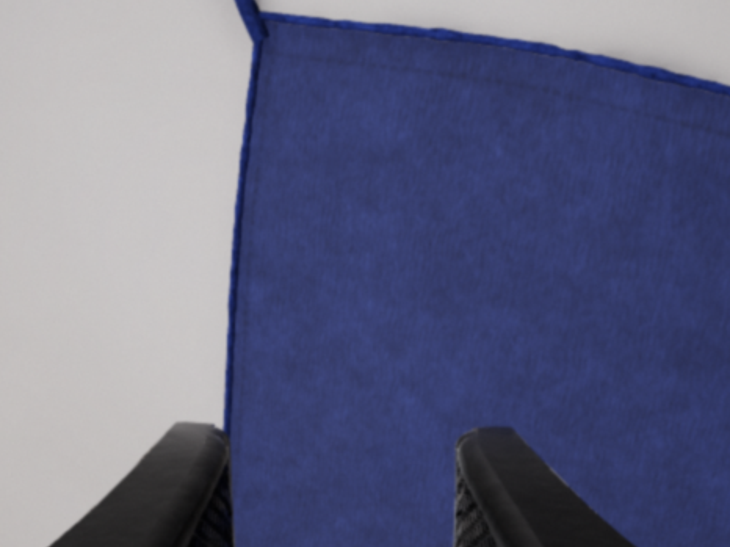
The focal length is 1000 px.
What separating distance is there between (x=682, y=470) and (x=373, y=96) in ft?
0.38

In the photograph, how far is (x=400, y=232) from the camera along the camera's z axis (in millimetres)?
251

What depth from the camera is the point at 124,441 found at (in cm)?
31.0

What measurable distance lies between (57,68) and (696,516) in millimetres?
207

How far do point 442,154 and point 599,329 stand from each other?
0.06m

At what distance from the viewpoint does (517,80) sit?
8.98 inches

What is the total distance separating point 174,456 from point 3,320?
0.24m

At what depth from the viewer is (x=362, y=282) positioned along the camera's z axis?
0.26 meters

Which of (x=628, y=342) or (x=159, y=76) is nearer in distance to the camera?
(x=628, y=342)

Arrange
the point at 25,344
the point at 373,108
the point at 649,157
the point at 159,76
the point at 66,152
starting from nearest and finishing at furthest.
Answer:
1. the point at 649,157
2. the point at 373,108
3. the point at 159,76
4. the point at 66,152
5. the point at 25,344

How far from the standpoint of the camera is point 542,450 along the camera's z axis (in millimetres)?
250

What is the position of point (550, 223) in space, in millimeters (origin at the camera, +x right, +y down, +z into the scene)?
(43, -12, 234)

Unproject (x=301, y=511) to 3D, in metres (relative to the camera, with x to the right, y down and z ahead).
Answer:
(-0.018, 0.069, 0.287)

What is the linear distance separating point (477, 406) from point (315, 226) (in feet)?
0.20

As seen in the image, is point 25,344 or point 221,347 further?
point 25,344

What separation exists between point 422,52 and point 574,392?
0.293ft

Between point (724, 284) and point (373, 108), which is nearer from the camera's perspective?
point (724, 284)

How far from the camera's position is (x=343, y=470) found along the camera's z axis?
0.909 feet

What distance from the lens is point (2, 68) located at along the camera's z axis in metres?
0.29

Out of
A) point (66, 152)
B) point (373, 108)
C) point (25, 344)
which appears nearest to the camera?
point (373, 108)

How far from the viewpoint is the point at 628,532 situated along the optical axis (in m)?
0.25

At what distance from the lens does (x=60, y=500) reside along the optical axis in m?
0.33

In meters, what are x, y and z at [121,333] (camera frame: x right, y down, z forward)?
(-0.073, 0.018, 0.298)
